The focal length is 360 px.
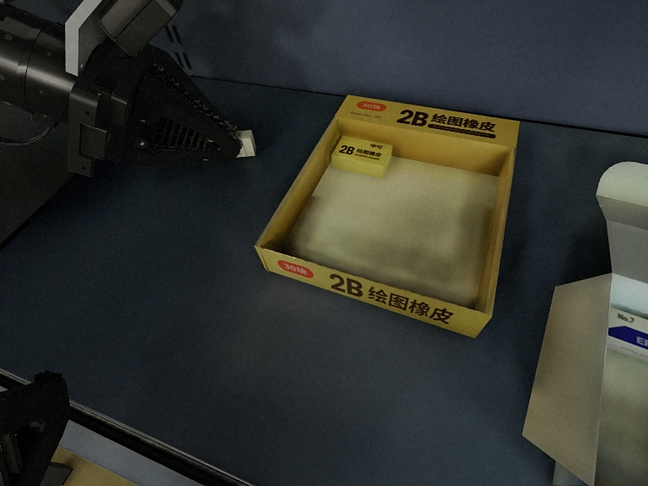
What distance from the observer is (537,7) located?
233mm

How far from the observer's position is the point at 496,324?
19.4cm

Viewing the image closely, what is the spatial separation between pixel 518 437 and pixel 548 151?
0.204 meters

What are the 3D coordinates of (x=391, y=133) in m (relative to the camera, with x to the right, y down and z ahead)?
(0.049, -0.078, 0.258)

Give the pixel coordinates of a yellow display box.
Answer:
(446, 213)

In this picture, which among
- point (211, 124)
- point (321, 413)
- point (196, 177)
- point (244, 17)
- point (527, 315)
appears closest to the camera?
point (321, 413)

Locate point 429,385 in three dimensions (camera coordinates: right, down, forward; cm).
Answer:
(5.2, 7.0, 17.9)

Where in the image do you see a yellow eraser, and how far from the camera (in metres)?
(363,157), 0.257 metres

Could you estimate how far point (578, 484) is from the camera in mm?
133

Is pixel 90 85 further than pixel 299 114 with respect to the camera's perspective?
No

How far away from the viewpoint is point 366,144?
26.4cm

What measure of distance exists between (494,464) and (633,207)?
6.60 inches

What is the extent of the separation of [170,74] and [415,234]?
0.195 metres

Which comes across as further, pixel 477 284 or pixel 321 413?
pixel 477 284

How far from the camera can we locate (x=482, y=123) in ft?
0.815

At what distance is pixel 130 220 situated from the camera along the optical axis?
10.10 inches

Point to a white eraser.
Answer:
(247, 135)

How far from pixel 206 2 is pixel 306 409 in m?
0.327

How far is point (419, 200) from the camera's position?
24.6cm

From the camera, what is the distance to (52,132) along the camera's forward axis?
0.326 m
